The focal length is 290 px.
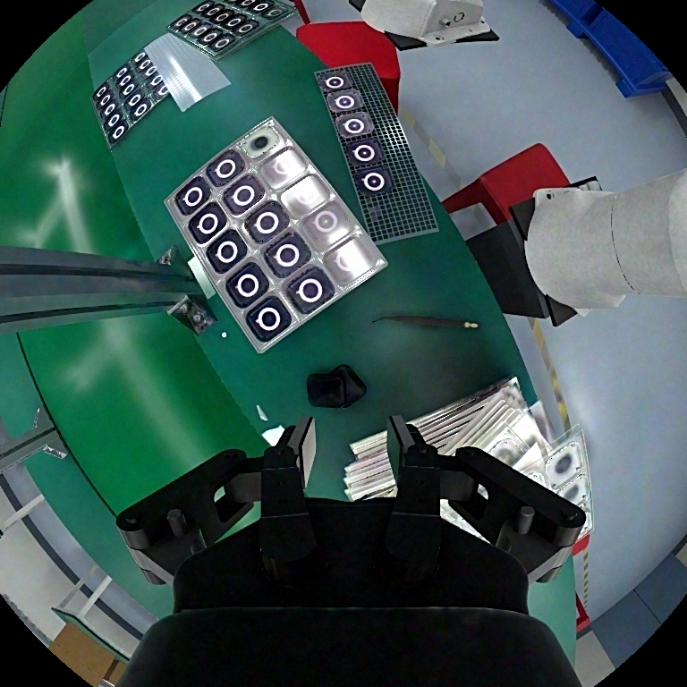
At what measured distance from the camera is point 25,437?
30.0 centimetres

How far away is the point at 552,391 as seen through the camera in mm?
1080

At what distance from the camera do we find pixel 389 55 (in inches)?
19.60

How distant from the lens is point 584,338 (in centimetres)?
103.9

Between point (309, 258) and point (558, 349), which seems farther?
point (558, 349)

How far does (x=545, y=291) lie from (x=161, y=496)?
16.42 inches

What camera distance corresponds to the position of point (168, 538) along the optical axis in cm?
6.1

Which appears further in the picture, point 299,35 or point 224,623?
point 299,35

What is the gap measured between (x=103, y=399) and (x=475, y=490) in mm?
532

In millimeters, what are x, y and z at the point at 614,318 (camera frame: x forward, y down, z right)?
(1018, -123, 1352)

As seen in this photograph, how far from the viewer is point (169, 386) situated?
36.1 cm

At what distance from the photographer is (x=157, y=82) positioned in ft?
0.904

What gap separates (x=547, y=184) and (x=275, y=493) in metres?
0.844

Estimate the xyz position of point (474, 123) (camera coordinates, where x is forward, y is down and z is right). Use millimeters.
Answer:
(915, -937, 559)

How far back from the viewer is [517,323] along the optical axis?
1041 mm

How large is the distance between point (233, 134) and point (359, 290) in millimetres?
272

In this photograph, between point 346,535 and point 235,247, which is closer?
point 346,535
